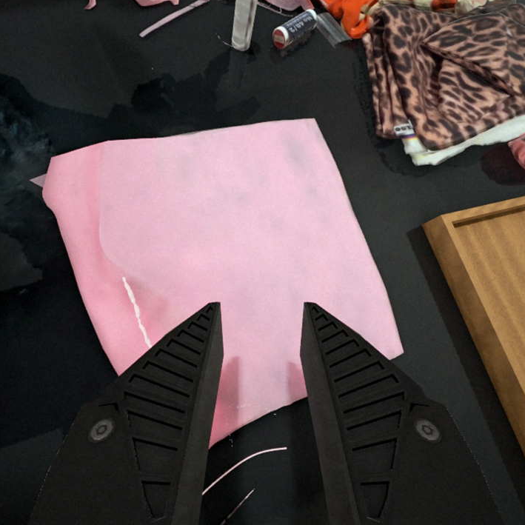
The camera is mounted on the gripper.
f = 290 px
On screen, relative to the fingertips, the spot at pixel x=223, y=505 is lower.
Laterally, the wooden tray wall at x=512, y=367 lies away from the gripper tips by 205 mm to the right.
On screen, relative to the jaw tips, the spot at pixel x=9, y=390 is lower.
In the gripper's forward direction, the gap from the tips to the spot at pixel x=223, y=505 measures 11 mm.
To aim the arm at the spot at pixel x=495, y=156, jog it 280 mm to the right and 26 mm up.
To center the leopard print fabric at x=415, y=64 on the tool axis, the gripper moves 171 mm to the right and 122 mm up.
